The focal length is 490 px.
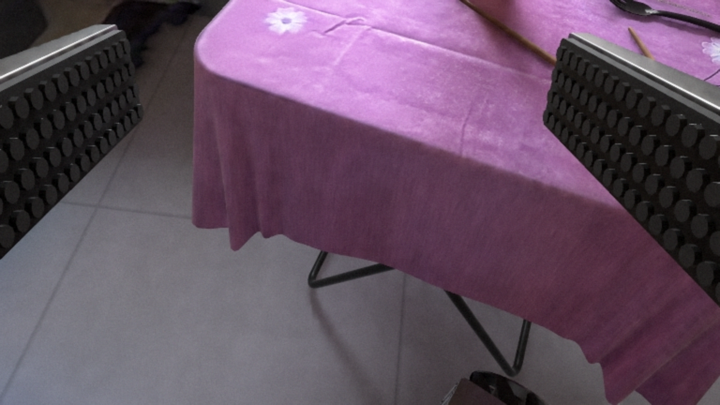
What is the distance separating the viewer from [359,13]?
553 millimetres

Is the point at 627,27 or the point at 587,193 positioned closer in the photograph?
the point at 587,193

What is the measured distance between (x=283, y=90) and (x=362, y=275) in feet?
1.80

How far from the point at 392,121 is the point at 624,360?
380 mm

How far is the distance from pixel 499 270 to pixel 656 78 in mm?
478

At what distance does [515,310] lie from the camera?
577 mm

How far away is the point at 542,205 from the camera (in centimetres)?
44.9

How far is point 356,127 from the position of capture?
18.35 inches

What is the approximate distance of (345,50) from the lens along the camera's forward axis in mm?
518

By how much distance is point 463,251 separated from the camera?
0.53 meters

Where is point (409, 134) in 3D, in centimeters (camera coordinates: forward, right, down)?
(45.8, 4.6, -6.3)

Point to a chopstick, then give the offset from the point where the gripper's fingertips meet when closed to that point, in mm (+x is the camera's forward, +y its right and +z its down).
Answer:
[524, 42], offset (404, 181, -136)

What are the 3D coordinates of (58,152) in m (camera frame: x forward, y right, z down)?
(0.080, -0.049, -0.008)

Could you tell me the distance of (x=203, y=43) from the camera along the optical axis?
51.4 cm

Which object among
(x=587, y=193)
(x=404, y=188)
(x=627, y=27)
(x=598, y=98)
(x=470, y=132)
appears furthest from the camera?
(x=627, y=27)

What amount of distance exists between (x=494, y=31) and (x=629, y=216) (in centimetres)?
25.0

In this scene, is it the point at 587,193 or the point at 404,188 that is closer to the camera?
the point at 587,193

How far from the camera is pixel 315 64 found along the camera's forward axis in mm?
504
